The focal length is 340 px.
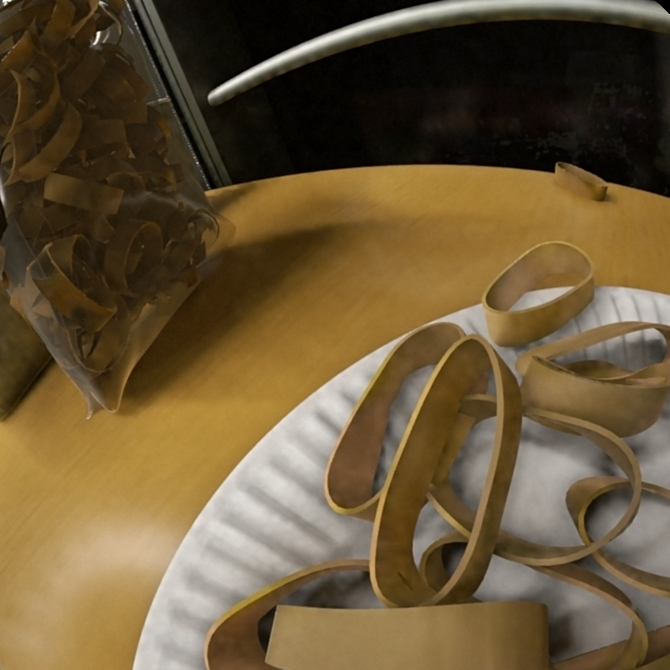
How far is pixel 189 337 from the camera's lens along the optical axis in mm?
169

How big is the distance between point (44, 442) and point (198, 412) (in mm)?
118

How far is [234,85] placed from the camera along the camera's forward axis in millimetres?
436

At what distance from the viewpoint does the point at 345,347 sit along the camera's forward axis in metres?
0.130

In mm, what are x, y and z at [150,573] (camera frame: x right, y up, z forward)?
(-56, -72, 75)

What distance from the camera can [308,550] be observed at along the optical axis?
0.218 ft

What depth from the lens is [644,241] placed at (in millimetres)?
130

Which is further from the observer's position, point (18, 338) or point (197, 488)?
point (18, 338)

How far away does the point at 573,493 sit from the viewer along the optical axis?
2.26 inches

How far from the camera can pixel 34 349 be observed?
0.205 m

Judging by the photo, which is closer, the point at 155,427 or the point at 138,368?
the point at 155,427

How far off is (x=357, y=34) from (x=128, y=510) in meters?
0.470

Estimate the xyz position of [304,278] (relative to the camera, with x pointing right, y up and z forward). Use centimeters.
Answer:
(-1.6, 3.0, 18.0)

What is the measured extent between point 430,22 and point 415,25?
0.058 ft

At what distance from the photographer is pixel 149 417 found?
130 mm

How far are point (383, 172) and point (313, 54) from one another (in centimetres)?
21.8

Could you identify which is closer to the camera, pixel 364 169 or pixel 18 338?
pixel 18 338
